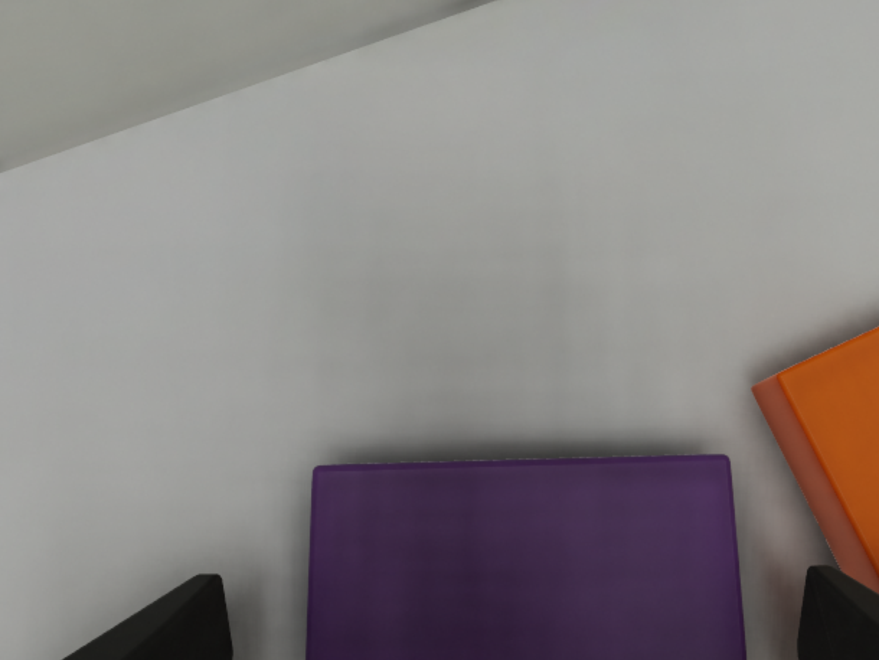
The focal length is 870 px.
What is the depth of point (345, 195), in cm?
14.6
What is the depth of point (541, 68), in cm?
15.3
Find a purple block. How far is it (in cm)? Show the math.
Pixel: (529, 607)
Edge pixels: (308, 575), (738, 560)
Apparent size = √((738 − 308)² + (575 − 560)²) = 430 px
Physical size ≈ 5.8 cm
Distance = focal length × physical size / apparent size = 870 × 5.8 / 430 = 11.7 cm
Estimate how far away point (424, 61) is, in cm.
15.3
